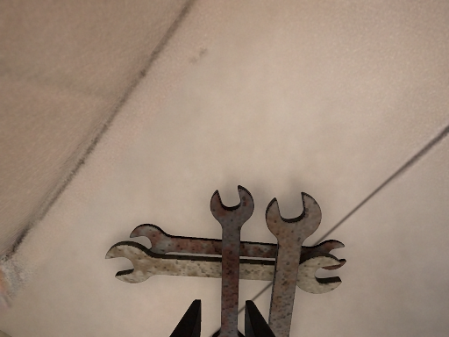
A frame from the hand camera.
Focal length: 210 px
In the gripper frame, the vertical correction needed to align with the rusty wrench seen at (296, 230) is 0.03 m up.
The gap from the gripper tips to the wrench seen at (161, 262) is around 0.05 m.
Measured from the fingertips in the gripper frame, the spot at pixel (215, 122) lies 0.00 m to the left, 0.08 m up and 0.03 m forward.
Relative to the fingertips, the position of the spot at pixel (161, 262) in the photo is higher.
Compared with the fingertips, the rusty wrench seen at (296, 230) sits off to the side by 0.04 m to the right.
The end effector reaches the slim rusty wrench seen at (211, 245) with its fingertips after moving 0.01 m to the left, 0.01 m up and 0.03 m forward.
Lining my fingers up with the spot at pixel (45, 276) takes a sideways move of 0.11 m to the left.
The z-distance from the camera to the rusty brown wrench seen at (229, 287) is 0.12 m.
